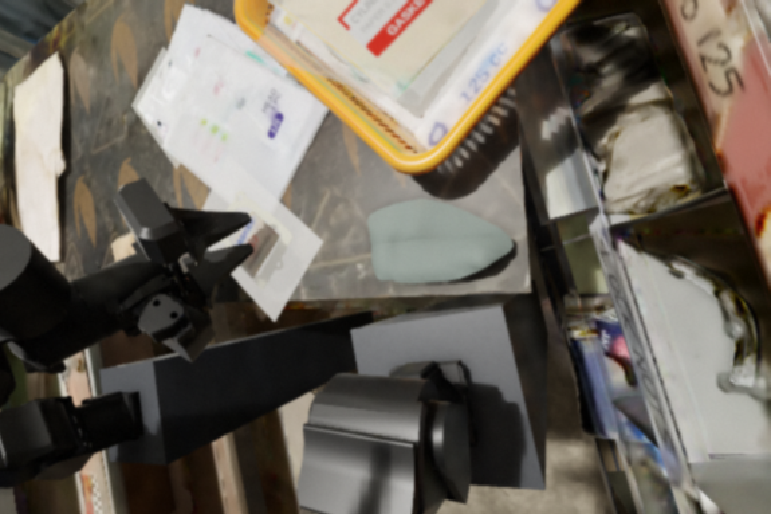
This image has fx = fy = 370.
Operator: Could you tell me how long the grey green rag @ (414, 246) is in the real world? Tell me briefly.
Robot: About 11.3 cm.
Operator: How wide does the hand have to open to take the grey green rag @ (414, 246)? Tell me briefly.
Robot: Probably around 6.7 cm.
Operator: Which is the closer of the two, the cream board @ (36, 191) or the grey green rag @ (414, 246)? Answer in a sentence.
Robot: The grey green rag is nearer.
